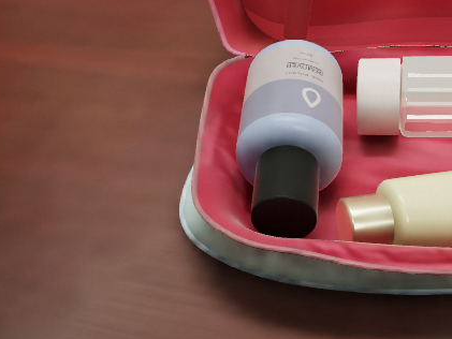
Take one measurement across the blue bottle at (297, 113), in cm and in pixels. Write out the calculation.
True span ≈ 4.4 cm
Opposite edges: (241, 109), (342, 117)
Span in the image = √((342 - 241)² + (117 - 109)²) = 101 px
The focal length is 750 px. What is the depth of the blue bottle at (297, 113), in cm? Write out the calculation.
Distance = focal length · true span / span in the image = 750 · 4.4 / 101 = 32.7 cm
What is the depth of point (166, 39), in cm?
44.3
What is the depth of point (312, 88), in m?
0.316
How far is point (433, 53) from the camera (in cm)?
36.5
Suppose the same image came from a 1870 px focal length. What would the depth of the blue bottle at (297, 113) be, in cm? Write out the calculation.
Distance = focal length · true span / span in the image = 1870 · 4.4 / 101 = 81.5 cm
